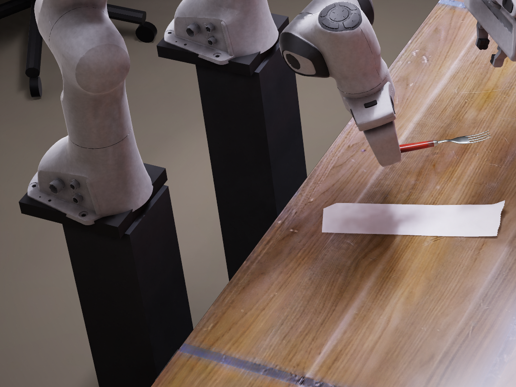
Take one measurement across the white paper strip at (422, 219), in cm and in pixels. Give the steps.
Actual size ≈ 30.3 cm
Edge pixels: (322, 221), (500, 218)
Size in the image = √((500 − 322)² + (221 − 218)²) = 178 px
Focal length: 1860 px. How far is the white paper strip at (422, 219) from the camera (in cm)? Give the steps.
Depth = focal length × actual size ÷ size in the image = 1860 × 30.3 ÷ 178 = 316.6 cm
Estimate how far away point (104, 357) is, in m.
3.46
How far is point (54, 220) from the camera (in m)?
3.25
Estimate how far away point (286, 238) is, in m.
3.16
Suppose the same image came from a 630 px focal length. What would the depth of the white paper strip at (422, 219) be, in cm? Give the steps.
Depth = focal length × actual size ÷ size in the image = 630 × 30.3 ÷ 178 = 107.2 cm
